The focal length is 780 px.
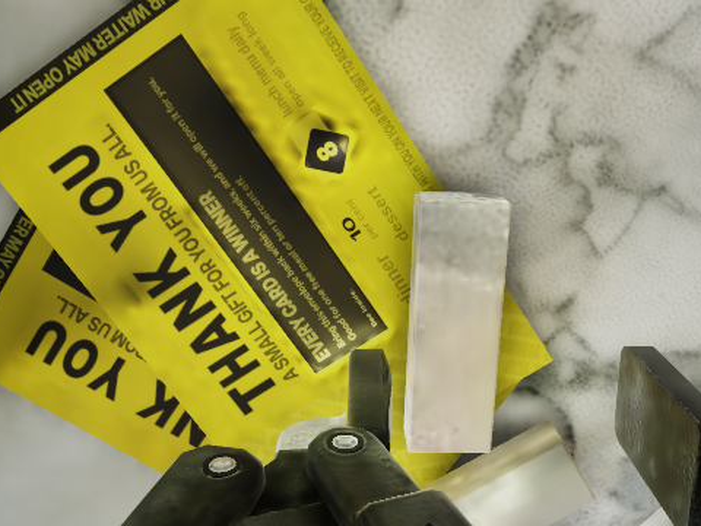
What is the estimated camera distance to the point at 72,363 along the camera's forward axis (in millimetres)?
238

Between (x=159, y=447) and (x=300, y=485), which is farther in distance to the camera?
(x=159, y=447)

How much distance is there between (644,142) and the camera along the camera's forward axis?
22.3 centimetres

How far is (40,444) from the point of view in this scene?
24.8cm

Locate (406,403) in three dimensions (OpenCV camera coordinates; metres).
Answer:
(0.017, 0.042, 0.235)

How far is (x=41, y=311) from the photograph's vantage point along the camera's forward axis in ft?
0.765

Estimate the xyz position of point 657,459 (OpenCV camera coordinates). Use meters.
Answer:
(0.057, 0.036, 0.146)

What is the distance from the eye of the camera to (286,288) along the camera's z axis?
231mm

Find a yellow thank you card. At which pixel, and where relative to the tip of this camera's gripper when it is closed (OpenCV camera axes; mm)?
(13, 342), offset (-134, -2, 66)

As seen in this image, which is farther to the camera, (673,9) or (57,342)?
(57,342)

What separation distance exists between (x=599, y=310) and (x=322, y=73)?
0.109 meters

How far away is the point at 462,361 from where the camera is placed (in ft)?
0.727

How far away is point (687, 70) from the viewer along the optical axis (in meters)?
0.218

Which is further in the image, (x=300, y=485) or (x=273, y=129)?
(x=273, y=129)

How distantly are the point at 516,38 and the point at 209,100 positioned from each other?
0.086m

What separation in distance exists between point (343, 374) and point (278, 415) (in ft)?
0.081

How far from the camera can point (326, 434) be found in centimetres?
12.3

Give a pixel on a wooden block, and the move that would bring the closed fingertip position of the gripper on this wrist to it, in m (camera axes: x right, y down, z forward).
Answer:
[463, 342], offset (0.000, -0.003, 0.049)

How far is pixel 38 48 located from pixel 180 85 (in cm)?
4.0
